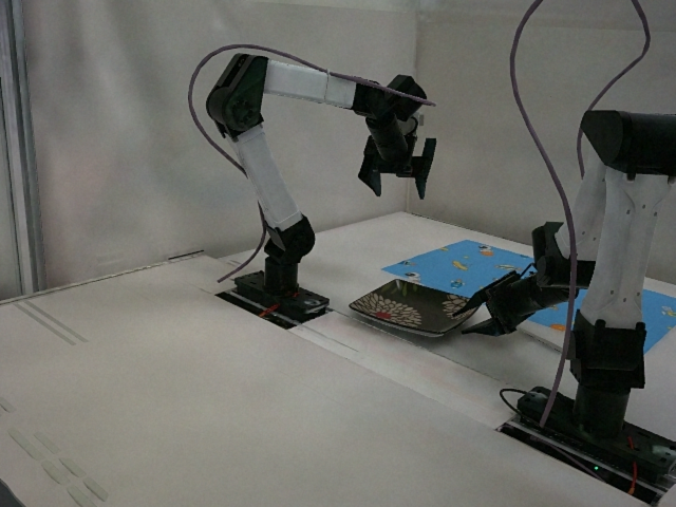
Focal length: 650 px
Can you tell how far the dark floral plate at (407, 297) is from the camera?

about 1.269 m

Does the spot at (143, 266) sit beyond the 1 m mark from the camera? Write 1 for yes and 0 for no.

1

Give the range difference of the spot at (274, 196) relative to the spot at (590, 245).

about 0.240 m

Give me the direct distance from the spot at (129, 312) to the dark floral plate at (407, 297).

about 0.520 m

